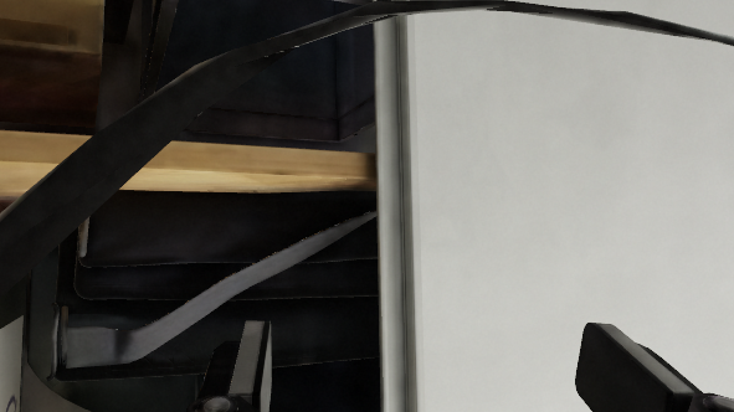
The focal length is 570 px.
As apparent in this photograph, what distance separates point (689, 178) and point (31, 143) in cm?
63.0

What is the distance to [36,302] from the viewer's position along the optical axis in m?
0.828

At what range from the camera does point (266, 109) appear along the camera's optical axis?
3.561 feet

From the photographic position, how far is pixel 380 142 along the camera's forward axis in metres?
0.490

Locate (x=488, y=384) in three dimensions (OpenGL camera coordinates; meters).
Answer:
(0.103, -0.152, -0.490)

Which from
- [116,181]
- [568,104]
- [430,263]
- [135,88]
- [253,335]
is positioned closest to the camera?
[116,181]

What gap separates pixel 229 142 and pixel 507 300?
717mm

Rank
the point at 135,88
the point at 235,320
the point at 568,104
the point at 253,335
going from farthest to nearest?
the point at 135,88, the point at 235,320, the point at 568,104, the point at 253,335

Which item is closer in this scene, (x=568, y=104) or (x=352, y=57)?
(x=568, y=104)

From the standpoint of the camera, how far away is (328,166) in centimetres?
48.6

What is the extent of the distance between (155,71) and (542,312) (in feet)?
1.784

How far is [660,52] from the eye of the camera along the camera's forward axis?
0.629m

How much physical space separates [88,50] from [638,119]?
0.536 meters

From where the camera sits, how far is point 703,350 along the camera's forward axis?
60.7cm

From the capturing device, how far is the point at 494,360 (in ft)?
1.624

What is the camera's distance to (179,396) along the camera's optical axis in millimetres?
902

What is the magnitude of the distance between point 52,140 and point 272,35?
0.769m

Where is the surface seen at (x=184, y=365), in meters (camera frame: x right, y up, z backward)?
(-0.192, -0.167, -0.585)

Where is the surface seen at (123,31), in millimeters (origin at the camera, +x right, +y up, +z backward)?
(-383, 275, -875)

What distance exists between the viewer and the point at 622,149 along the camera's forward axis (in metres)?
0.589

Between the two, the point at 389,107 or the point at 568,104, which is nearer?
the point at 389,107

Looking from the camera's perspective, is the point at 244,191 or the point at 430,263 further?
the point at 244,191

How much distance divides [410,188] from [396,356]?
14.2cm
